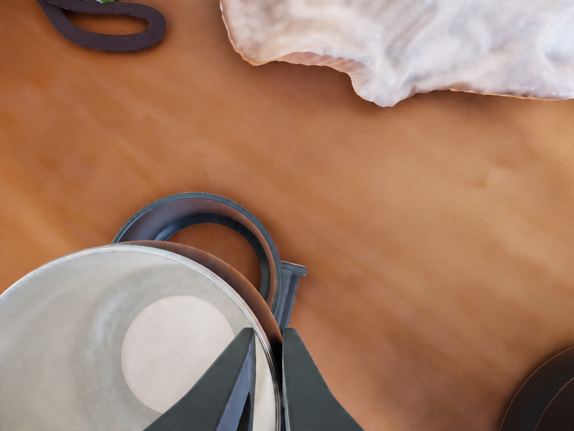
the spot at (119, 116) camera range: 7.3 in
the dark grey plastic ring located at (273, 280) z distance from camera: 6.2 in
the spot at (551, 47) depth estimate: 6.1 in
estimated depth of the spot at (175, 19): 7.6 in
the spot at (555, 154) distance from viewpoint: 7.4 in
